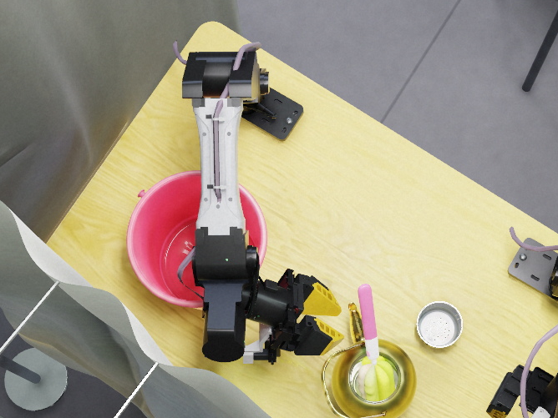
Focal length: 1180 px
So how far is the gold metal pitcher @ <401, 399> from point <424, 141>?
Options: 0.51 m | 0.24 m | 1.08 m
1.08 m
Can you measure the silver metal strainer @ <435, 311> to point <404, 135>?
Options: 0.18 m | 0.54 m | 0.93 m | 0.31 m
0.93 m
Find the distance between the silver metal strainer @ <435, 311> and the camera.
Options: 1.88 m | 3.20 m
1.88 m
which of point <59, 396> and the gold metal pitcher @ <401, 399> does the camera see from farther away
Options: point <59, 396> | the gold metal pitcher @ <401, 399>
point <59, 396>
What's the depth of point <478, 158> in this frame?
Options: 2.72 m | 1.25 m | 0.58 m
2.72 m
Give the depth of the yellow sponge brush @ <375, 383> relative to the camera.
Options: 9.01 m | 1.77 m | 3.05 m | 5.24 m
1.77 m
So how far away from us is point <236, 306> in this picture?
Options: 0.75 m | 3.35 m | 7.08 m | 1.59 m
1.59 m
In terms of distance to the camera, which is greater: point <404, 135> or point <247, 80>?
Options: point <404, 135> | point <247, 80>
point <404, 135>
